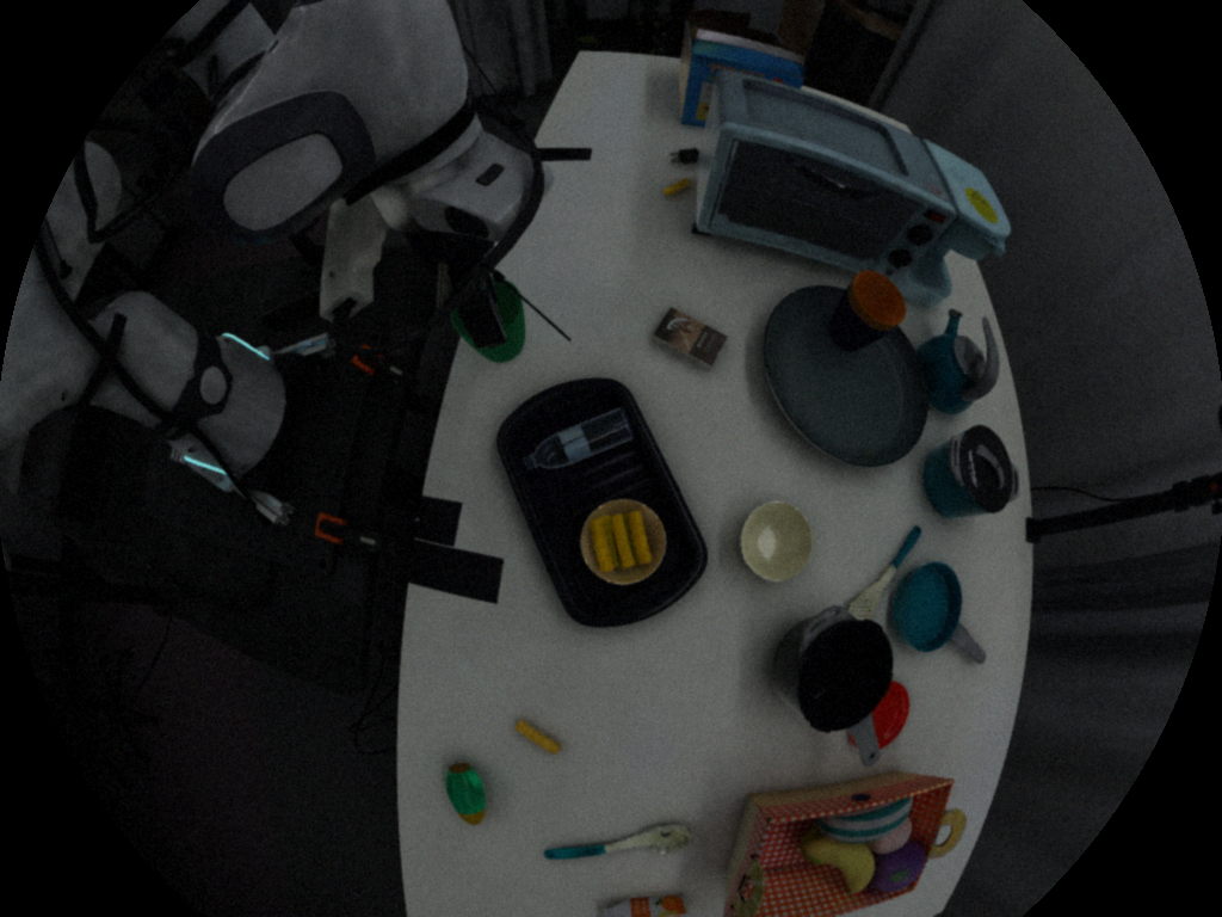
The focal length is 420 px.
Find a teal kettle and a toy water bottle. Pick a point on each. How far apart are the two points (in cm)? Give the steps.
Teal kettle: pixel (949, 380), depth ≈ 44.0 cm
Toy water bottle: pixel (548, 453), depth ≈ 42.6 cm
Difference across the image ≈ 53.1 cm
Depth difference = 44.0 − 42.6 = 1.4 cm
Straight-line distance = √(difference across the image² + depth difference²) = √(53.1² + 1.4²) = 53.1 cm
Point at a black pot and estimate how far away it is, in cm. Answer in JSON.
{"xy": [855, 657], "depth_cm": 39.2}
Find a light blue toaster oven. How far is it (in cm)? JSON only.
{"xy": [769, 184], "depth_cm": 40.6}
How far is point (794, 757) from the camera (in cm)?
37.6
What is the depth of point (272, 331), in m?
0.47
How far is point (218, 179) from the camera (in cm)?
10.9
